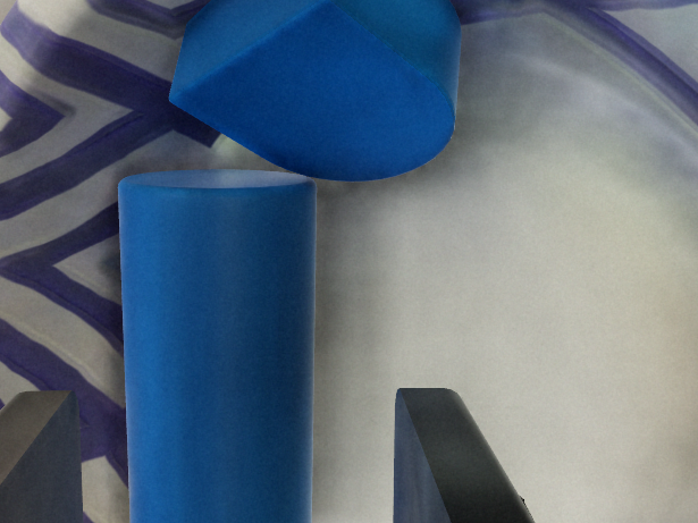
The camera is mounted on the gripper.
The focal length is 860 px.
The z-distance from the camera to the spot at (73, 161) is 12.9 cm.
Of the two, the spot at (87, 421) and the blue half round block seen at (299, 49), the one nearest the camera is the blue half round block seen at (299, 49).
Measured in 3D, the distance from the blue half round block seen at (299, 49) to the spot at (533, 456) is 7.1 cm.
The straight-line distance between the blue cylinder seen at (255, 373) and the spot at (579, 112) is 5.7 cm.
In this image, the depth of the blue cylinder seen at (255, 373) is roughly 12.0 cm.
